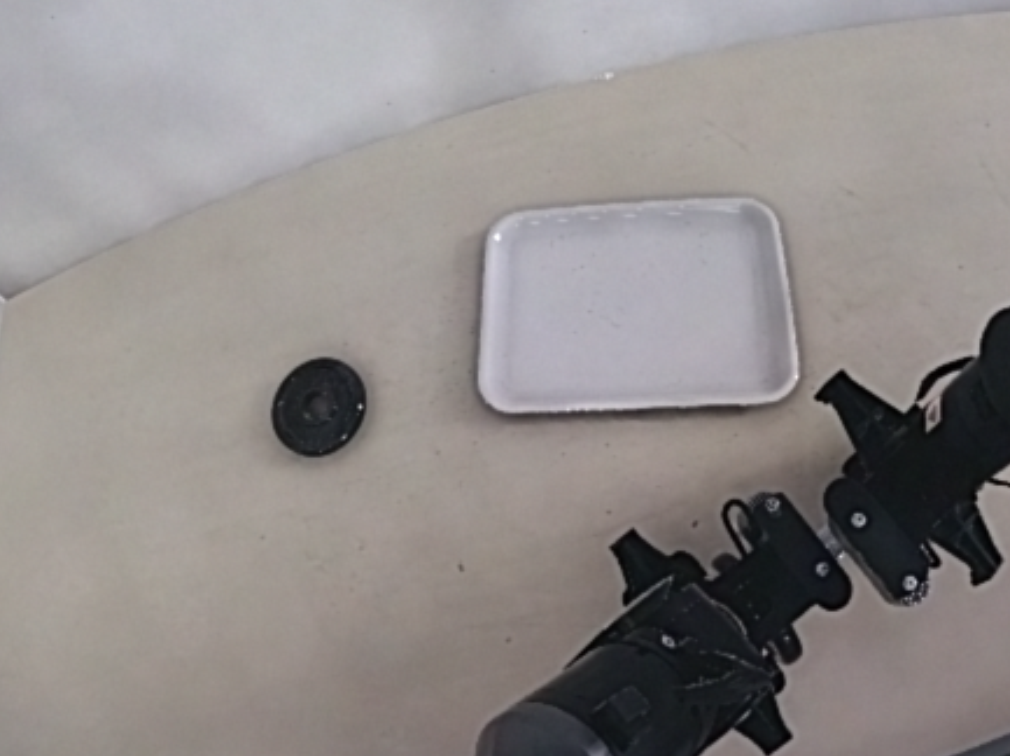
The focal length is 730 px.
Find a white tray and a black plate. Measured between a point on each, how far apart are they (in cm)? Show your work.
White tray: pixel (658, 292), depth ≈ 60.6 cm
Black plate: pixel (295, 393), depth ≈ 64.9 cm
Difference in the image plane ≈ 33.3 cm
Depth difference = 64.9 - 60.6 = 4.3 cm
Distance = sqrt(difference in the image plane^2 + depth difference^2) = sqrt(33.3^2 + 4.3^2) = 33.6 cm
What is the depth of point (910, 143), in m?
0.602
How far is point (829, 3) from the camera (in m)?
0.631
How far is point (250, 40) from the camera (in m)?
0.585
